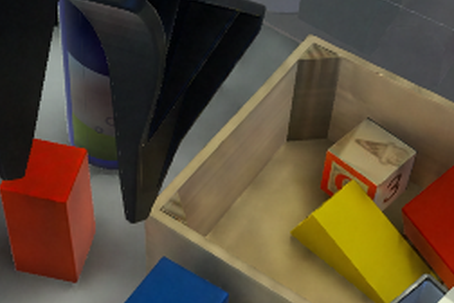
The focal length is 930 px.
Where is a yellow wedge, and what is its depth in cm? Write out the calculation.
Position in the image: (379, 253)
Endpoints: (343, 275), (396, 230)
Span in the image = √((396 - 343)² + (275 - 230)²) = 70 px
True span ≈ 3.1 cm
Depth = focal length × true span / span in the image = 930 × 3.1 / 70 = 41.2 cm
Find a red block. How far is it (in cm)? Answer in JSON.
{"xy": [40, 217], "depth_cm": 37.8}
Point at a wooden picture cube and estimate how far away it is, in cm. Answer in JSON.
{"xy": [384, 184], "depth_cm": 42.0}
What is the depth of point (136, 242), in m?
0.43
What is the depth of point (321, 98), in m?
0.45
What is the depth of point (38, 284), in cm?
40.8
